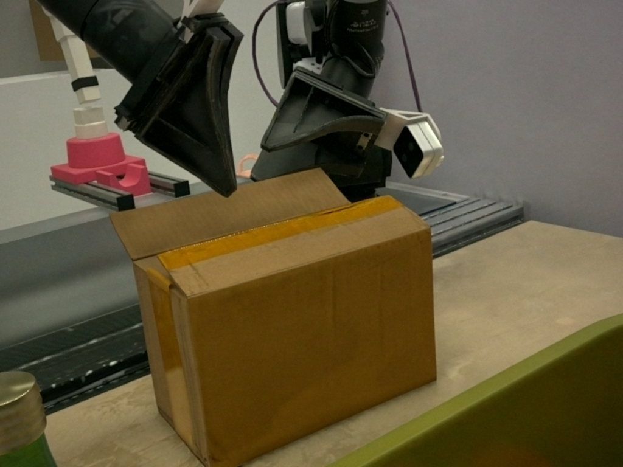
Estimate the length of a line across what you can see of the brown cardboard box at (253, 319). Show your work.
Real span ≈ 23.1 cm
Opposite edges: (146, 346), (433, 274)
Span in the image = √((433 - 146)² + (346 - 274)²) = 296 px
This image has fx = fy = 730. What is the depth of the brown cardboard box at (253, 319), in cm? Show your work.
Distance from the camera = focal length × real span / span in the image = 730 × 23.1 / 296 = 57.0 cm
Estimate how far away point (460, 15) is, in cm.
106.6
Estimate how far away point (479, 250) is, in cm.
91.3
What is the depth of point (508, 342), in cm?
66.8
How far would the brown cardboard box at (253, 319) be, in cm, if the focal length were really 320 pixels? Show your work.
Distance from the camera = focal length × real span / span in the image = 320 × 23.1 / 296 = 25.0 cm
